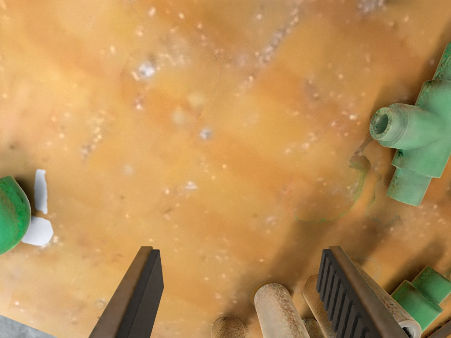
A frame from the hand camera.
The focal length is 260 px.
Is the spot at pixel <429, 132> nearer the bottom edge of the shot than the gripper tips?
No.
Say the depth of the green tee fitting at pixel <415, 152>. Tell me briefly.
I'd estimate 15.8 cm.
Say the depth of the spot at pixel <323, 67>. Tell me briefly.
I'd estimate 16.2 cm.
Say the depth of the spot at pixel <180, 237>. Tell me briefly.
I'd estimate 18.0 cm.
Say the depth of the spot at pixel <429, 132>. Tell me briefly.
I'd estimate 14.9 cm.
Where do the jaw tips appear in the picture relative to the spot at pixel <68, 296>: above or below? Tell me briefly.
The jaw tips appear above the spot at pixel <68, 296> in the picture.
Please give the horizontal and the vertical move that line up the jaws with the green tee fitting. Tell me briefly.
11.0 cm right and 2.7 cm up, roughly.
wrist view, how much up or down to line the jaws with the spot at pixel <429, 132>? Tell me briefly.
4.0 cm up in the wrist view.
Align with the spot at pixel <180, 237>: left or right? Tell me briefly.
Left, as far as I can tell.
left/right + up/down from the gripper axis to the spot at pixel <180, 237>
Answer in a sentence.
It's 3.7 cm left and 3.5 cm down in the gripper's frame.
